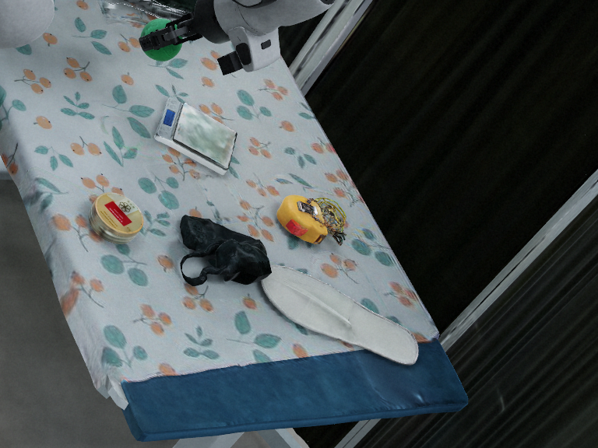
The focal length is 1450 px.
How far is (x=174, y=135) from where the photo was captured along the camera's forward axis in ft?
7.213

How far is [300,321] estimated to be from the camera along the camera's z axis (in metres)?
2.085

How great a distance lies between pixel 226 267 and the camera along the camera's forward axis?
2031 mm

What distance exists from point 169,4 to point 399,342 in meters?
0.692

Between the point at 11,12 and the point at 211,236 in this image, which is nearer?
the point at 11,12

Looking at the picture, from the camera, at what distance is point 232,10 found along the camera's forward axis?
78.10 inches

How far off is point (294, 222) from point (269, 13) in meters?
0.376

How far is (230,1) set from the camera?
198.4 cm

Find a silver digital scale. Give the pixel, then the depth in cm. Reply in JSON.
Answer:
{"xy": [214, 145], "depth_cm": 223.5}

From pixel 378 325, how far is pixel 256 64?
1.466 ft

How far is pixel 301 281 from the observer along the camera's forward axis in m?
2.145

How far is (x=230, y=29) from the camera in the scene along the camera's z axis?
2005mm

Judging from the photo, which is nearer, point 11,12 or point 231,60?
point 11,12

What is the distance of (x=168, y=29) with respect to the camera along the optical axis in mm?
2037

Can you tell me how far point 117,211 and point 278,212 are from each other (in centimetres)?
30.6

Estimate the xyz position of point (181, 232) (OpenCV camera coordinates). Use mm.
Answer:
(-169, 12, 2079)

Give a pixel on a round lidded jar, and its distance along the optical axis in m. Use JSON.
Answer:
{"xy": [99, 232], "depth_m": 1.984}

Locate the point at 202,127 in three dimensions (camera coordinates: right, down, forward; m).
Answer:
(-0.150, -0.149, 2.248)

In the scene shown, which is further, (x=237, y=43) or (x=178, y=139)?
(x=178, y=139)
